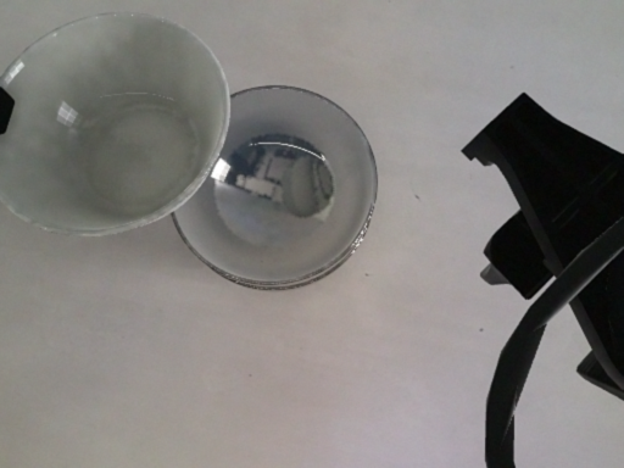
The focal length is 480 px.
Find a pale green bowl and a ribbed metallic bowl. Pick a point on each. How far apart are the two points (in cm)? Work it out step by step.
Pale green bowl: at (109, 111), depth ≈ 30.4 cm
Ribbed metallic bowl: at (271, 223), depth ≈ 37.7 cm
Gap in the image plane ≈ 11.9 cm
Depth gap = 37.7 − 30.4 = 7.3 cm
Distance = √(gap in the image plane² + depth gap²) = √(11.9² + 7.3²) = 14.0 cm
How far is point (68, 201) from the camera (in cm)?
27.6
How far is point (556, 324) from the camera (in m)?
0.39
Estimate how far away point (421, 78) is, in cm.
44.4
